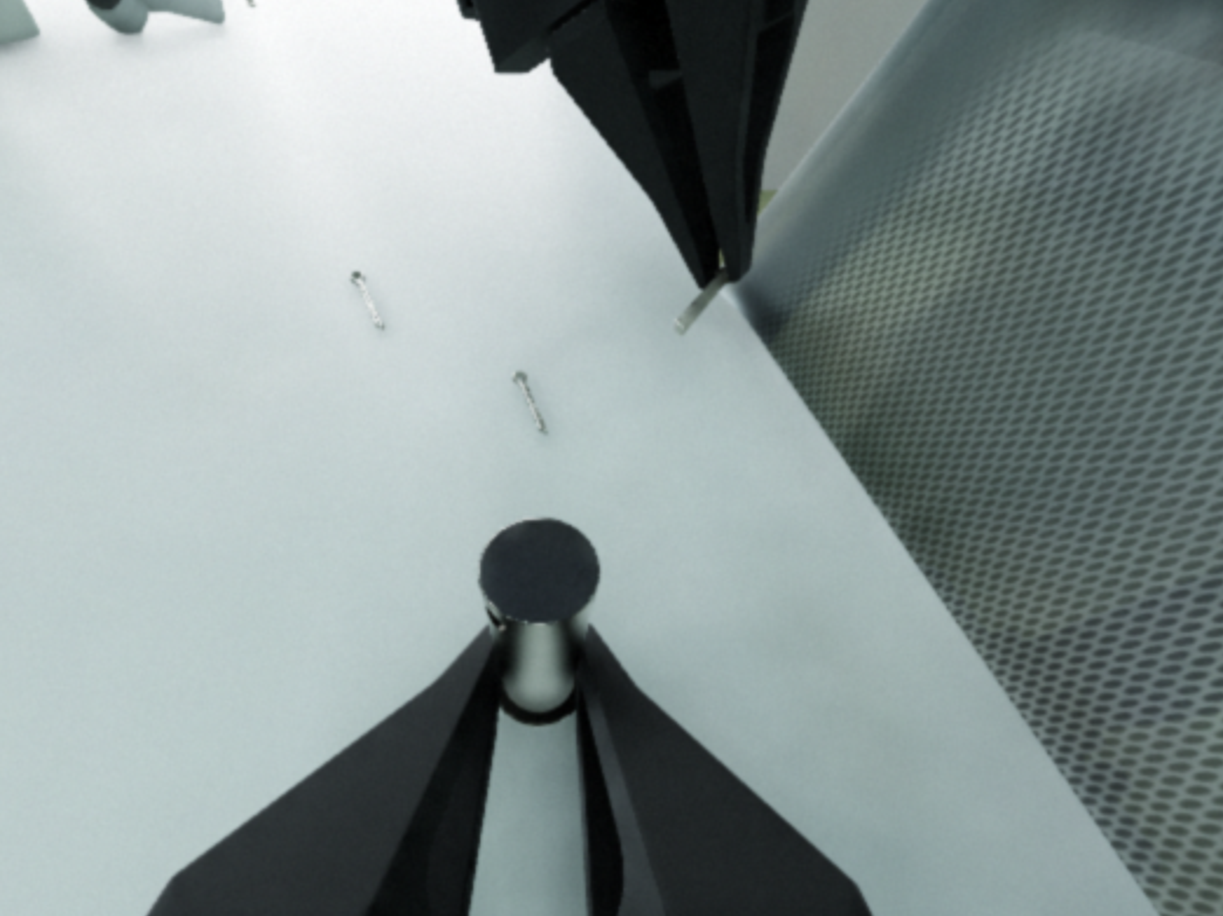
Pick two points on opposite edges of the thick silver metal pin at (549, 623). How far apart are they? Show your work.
True span ≈ 1.6 cm
Edge pixels: (487, 623), (587, 623)
Apparent span = 587 - 487 = 100 px
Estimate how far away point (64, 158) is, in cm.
31.2
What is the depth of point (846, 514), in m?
0.18
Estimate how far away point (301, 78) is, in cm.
42.8
